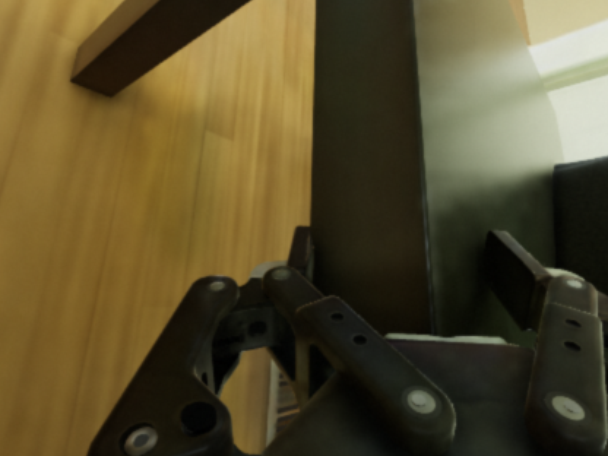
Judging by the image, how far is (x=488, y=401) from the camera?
0.256 feet

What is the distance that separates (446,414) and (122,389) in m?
0.50

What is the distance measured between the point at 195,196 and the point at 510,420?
1.779ft

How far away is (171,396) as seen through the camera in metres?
0.08

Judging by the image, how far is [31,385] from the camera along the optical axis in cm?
41.1

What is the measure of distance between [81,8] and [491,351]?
58.7 centimetres

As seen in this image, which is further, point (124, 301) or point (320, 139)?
point (124, 301)

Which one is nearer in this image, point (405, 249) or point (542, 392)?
point (542, 392)

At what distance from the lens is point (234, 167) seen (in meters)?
0.63

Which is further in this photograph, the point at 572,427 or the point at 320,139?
the point at 320,139

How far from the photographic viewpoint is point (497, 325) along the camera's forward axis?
0.16 m

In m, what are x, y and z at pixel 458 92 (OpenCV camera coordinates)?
(0.072, -0.064, 0.164)

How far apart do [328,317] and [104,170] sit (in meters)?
0.47

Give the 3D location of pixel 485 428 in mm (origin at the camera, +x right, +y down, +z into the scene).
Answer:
(34, 36, 73)

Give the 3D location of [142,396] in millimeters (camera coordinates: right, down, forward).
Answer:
(-31, 31, 77)

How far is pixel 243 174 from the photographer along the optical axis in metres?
0.64

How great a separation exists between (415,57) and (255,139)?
22.36 inches

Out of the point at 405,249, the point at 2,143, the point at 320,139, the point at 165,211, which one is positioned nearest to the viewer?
the point at 405,249

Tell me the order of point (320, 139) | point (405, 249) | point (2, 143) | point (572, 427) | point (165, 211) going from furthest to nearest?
1. point (165, 211)
2. point (2, 143)
3. point (320, 139)
4. point (405, 249)
5. point (572, 427)

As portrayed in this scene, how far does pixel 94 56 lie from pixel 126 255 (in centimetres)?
24.1

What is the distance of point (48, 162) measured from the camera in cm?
42.6

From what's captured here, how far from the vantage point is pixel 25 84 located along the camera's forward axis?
41.0 centimetres

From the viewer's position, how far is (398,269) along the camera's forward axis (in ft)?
0.41
